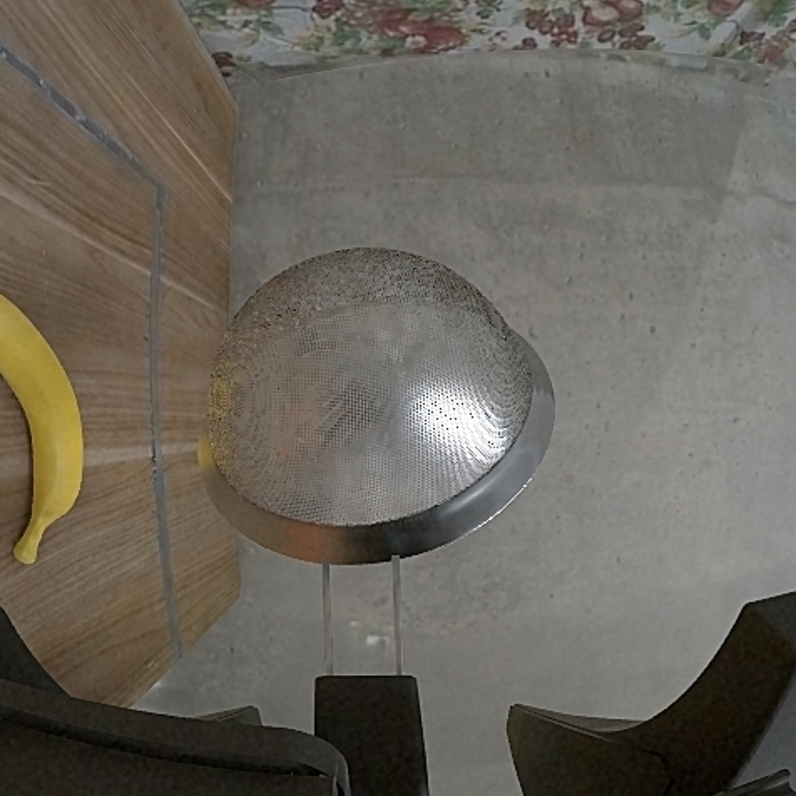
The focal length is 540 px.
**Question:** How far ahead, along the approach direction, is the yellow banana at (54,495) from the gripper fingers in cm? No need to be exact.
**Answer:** 15 cm

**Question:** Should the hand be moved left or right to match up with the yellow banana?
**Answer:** Left

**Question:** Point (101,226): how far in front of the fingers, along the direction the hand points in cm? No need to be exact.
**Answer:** 30 cm

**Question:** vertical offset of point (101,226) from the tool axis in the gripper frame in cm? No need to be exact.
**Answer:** 16 cm up

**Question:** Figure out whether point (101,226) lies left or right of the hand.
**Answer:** Left

